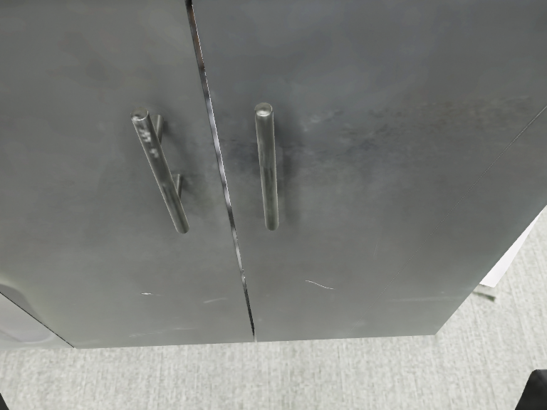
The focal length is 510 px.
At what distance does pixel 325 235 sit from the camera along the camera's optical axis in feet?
1.767

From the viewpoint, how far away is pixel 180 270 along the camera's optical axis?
0.604 m

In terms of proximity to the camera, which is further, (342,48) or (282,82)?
(282,82)

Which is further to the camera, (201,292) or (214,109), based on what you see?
(201,292)

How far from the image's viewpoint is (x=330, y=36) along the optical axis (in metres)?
0.310

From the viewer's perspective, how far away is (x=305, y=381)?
3.088 feet

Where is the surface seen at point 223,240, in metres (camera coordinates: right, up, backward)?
(-0.053, -0.038, -0.541)

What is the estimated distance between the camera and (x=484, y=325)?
38.82 inches

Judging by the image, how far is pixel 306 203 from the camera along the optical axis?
480mm

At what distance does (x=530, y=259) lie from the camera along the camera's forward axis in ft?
3.458

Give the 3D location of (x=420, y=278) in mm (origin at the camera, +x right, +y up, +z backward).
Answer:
(189, -95, -653)

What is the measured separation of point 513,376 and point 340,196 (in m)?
0.682

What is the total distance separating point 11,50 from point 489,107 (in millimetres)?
325

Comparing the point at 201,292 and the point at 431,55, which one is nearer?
the point at 431,55

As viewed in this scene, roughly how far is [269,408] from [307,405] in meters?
0.069

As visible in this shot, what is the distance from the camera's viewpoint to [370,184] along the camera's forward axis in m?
0.456

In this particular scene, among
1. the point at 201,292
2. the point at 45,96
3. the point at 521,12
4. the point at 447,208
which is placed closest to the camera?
the point at 521,12

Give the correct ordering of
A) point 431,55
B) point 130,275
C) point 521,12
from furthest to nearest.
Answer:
point 130,275 → point 431,55 → point 521,12

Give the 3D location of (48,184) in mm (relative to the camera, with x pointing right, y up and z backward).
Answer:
(-194, 18, -439)

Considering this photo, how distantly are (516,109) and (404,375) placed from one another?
690 millimetres

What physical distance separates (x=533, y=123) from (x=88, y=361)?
0.879m

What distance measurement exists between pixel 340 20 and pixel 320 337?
2.172ft

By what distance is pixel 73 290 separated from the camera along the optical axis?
649 millimetres
